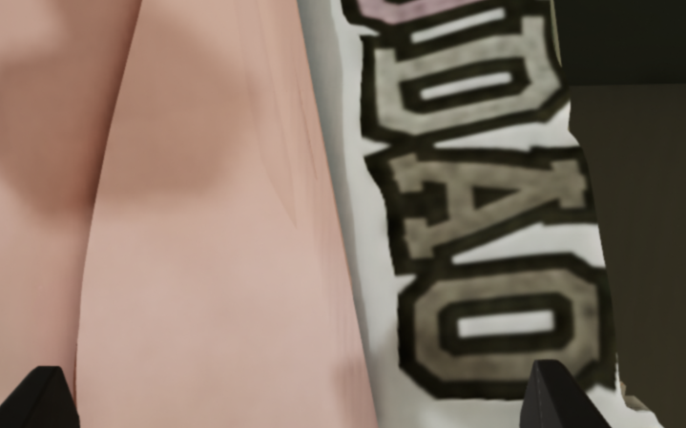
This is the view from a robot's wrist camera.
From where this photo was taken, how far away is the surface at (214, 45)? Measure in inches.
approx. 6 in
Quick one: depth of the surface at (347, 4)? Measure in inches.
approx. 7 in
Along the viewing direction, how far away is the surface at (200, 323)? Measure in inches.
approx. 6 in
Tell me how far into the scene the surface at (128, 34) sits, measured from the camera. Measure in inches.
approx. 6 in
